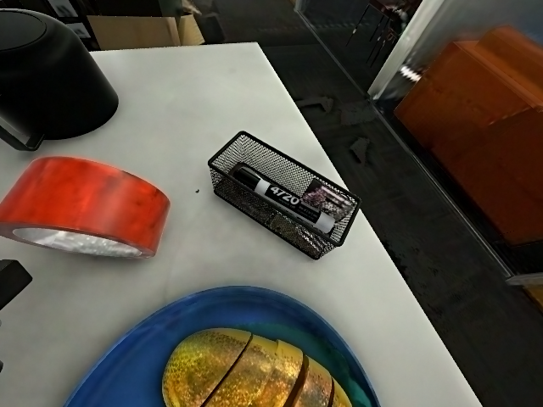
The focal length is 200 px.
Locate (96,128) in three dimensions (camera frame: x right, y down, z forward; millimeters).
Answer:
(-233, -100, 263)

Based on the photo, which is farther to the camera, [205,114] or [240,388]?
[205,114]

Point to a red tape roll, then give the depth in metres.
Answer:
[59, 209], 0.120 metres

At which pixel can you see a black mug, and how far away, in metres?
(76, 97), 0.230 metres

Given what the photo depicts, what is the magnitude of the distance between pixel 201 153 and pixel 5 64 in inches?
7.29

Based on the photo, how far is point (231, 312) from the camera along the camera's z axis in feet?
0.620

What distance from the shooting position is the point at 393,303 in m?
0.217

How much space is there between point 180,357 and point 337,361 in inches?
5.39

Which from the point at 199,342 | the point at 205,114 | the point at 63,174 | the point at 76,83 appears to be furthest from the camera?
the point at 205,114

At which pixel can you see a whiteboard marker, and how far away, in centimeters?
(322,219), 21.2 centimeters

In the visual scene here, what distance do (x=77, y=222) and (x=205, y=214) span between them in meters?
0.120

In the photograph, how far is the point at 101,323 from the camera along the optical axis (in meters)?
0.176

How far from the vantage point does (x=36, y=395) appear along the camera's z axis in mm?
152

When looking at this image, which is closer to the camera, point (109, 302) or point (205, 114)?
point (109, 302)

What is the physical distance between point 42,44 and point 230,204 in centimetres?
24.4

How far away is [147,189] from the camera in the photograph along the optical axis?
0.520ft

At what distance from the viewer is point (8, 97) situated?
19.9 centimetres

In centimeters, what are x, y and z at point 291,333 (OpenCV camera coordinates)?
(1.9, 12.3, 18.8)

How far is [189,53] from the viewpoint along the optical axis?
0.365 metres

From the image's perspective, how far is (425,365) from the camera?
19.5 cm

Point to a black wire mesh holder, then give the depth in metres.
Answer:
(331, 184), 0.202 metres
